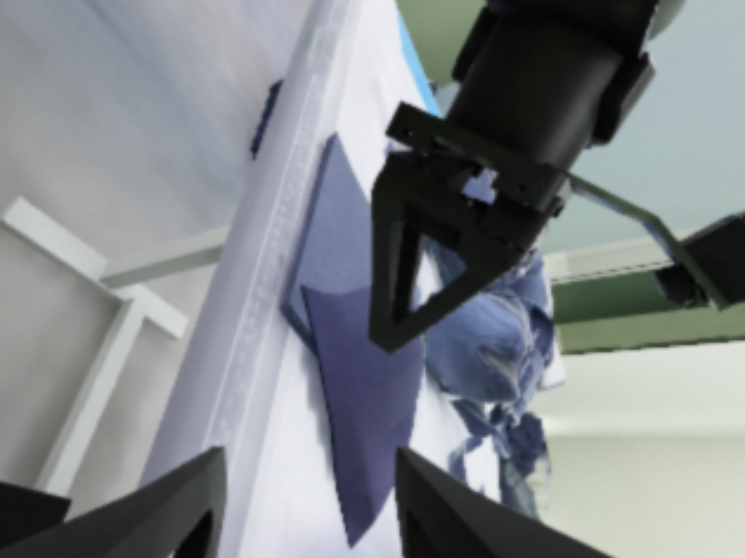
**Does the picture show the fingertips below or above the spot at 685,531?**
In the picture, the fingertips are above the spot at 685,531.

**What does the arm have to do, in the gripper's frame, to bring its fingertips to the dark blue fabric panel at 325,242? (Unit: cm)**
0.5 cm right, 2.7 cm up and 18.0 cm forward, gripper frame.

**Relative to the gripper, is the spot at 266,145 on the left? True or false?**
True

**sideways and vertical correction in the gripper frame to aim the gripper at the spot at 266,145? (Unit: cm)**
To line the gripper up with the spot at 266,145 in its own frame, it should move 3.5 cm left and 8.6 cm up.

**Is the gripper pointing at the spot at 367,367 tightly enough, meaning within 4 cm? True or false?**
False

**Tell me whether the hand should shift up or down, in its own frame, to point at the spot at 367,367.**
In the tool frame, pointing straight at the spot at 367,367 requires the gripper to move down.

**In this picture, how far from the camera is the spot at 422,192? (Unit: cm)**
18.1 cm from the camera.

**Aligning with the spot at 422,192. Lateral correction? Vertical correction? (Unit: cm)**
4.3 cm right and 6.2 cm up in the end effector's frame.

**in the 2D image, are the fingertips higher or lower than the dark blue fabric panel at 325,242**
The fingertips are lower in the 2D image.

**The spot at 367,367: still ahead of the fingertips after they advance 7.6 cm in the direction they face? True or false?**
True

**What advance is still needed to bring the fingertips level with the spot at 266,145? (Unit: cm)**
Approximately 22.0 cm.

